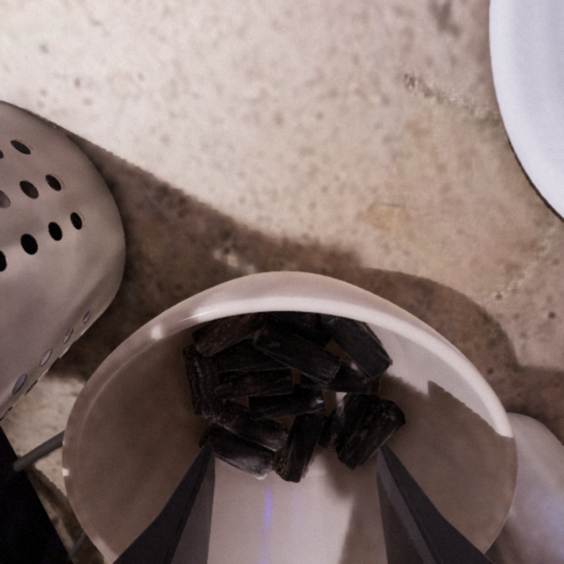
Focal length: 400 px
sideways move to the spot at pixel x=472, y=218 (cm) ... right by 8
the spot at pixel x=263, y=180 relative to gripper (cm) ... left by 1, up by 8, forward by 8
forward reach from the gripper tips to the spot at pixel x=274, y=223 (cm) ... 8
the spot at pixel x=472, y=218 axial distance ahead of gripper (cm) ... 8
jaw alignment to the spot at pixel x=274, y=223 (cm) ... left by 1, up by 7
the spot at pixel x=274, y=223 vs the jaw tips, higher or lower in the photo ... higher
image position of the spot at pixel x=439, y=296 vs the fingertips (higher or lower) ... higher
